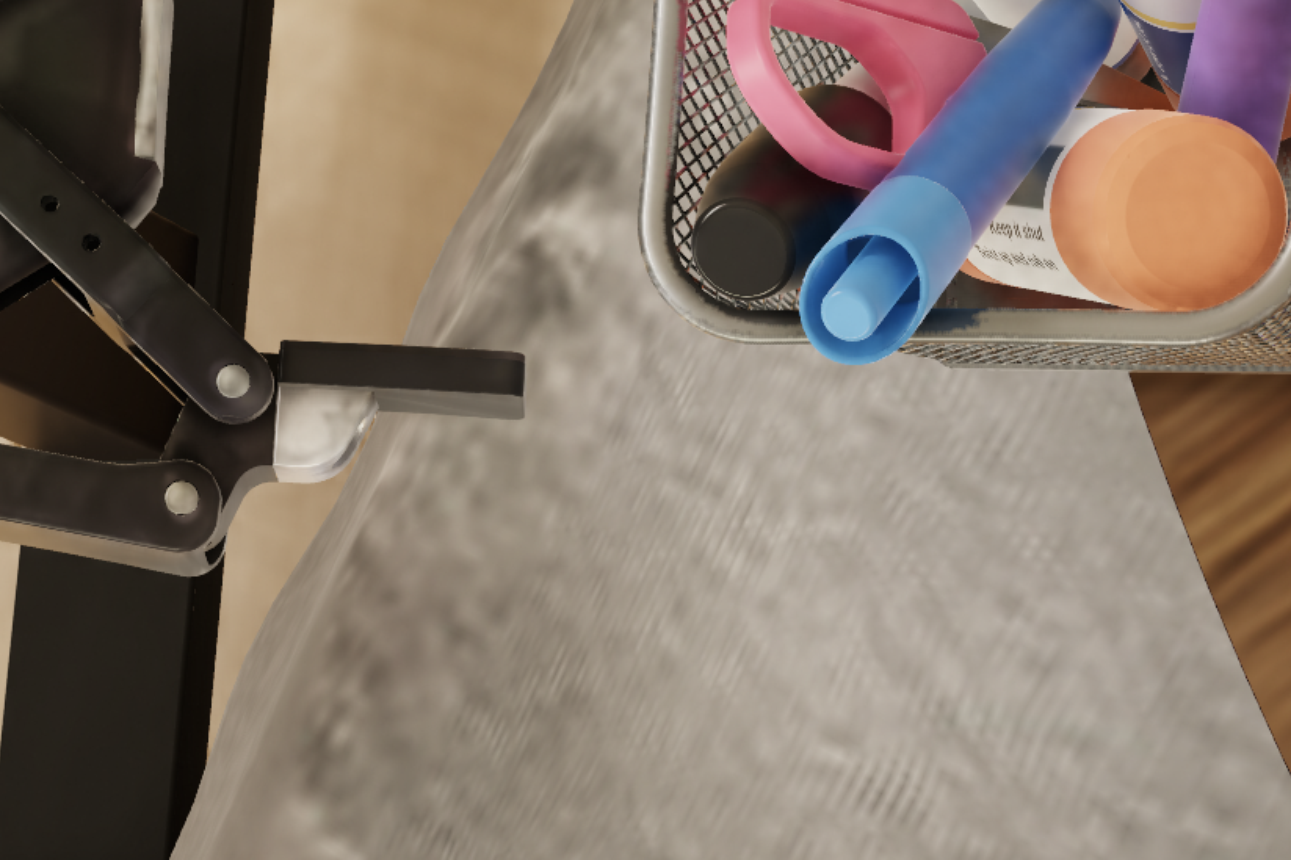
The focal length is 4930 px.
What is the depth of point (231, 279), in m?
1.757
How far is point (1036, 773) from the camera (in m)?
1.264
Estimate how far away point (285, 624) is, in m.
1.514
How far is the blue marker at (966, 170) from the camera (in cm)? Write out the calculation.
True size ≈ 1.6 cm
Edges: (919, 135), (1007, 201)
Size in the image = √((1007 − 919)² + (201 − 135)²) = 110 px
Depth = focal length × true size ÷ size in the image = 4930 × 1.6 ÷ 110 = 71.7 cm
